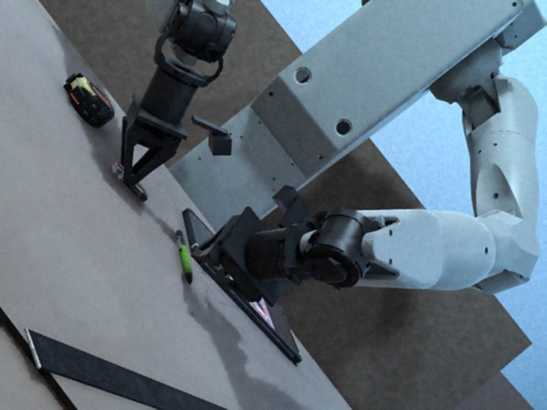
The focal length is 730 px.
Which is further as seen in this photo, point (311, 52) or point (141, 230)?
point (311, 52)

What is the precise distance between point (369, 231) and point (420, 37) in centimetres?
66.4

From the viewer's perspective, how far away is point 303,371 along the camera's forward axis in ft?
3.79

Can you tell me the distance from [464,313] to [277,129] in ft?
2.94

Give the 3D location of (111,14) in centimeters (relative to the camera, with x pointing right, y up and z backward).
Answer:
(-45.2, 53.1, -204.9)

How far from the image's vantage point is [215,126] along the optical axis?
37.97 inches

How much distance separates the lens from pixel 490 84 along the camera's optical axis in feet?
4.57

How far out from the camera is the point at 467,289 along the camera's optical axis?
1992 millimetres

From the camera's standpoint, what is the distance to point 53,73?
1.05 m

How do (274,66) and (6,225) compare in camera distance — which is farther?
(274,66)

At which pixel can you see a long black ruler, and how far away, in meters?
[143,392], 0.572 meters

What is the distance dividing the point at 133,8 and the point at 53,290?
163.1 centimetres

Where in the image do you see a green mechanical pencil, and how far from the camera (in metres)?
(188, 273), 0.910 metres

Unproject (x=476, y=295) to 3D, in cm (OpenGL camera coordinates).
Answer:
(55.1, -24.7, -199.1)

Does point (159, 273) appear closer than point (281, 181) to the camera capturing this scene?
Yes

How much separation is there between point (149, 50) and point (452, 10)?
0.99 metres

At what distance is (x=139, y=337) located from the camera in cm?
64.9

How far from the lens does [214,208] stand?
1414 mm

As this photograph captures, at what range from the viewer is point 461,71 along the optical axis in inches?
53.96
